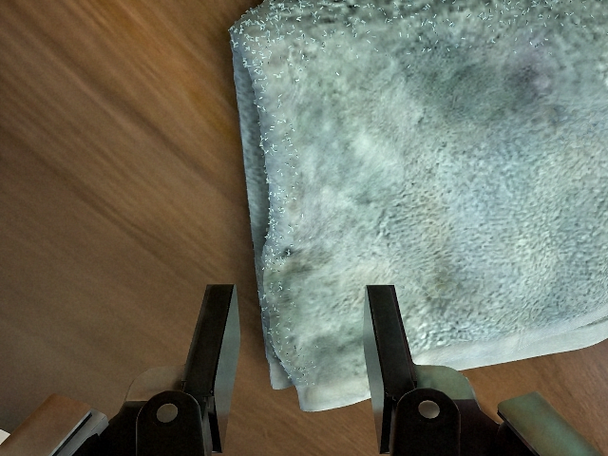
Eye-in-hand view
**Question:** Estimate the left/right move needed to align the gripper with the spot at (338, 237). Use a full sentence.
**Answer:** The left/right displacement of the spot at (338, 237) relative to the tool tip is 0.5 inches right.

**Question:** How much farther forward along the approach axis is the spot at (64, 326) than the fingertips? Use a full sentence.
**Answer:** To be level with the spot at (64, 326), the gripper must still advance 2.0 inches.

**Question:** In the direction the gripper is pointing, how far off is the spot at (307, 295)? Use a full sentence.
**Answer:** The approach-axis offset between the TCP and the spot at (307, 295) is 2.0 inches.

**Question:** Approach-axis distance from fingertips to the spot at (338, 237), please. Use a full sentence.
**Answer:** The forward distance from the fingertips along the gripper's axis to the spot at (338, 237) is 2.0 inches.

**Question:** The spot at (64, 326) sits on which side of the fingers, left or right? Use a full sentence.
**Answer:** To center on the spot at (64, 326), the arm must translate left.

**Question:** Is the spot at (307, 295) left or right of the gripper, and by how much? Use a full sentence.
**Answer:** In the left-right direction, the spot at (307, 295) is displaced from the claw by 0.1 inches right.

